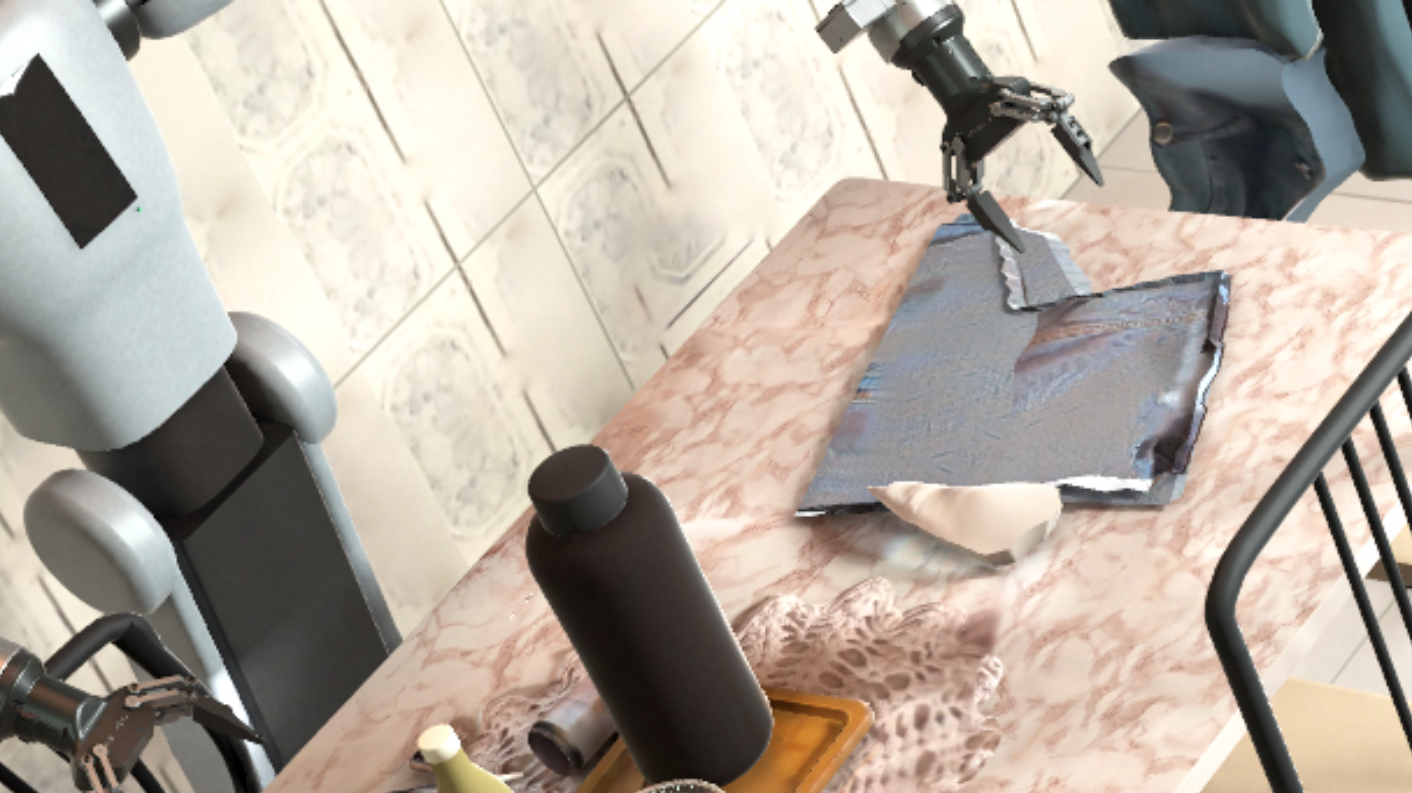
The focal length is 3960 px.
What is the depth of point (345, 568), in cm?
354.9
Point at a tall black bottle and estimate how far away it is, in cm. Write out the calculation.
Location: (708, 708)
Opposite edges: (586, 671), (718, 605)
Apparent size = √((718 − 586)² + (671 − 605)²) = 148 px
True size ≈ 11.1 cm
Depth = focal length × true size ÷ apparent size = 3960 × 11.1 ÷ 148 = 297.0 cm
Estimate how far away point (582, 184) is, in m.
4.337
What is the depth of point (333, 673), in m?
3.580
